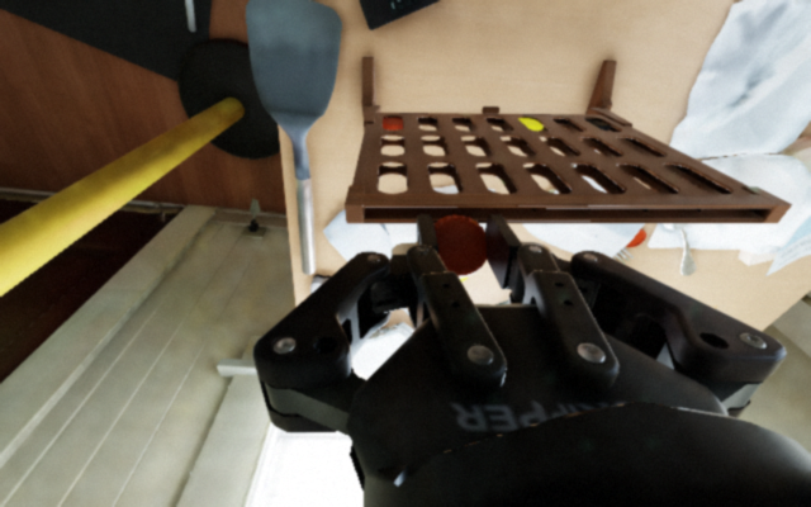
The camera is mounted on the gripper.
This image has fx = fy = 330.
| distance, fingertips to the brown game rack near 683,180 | 6.6 inches |
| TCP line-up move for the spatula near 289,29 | 5.4 inches to the left / 4.3 inches up |
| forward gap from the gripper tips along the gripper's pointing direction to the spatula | 9.6 inches |
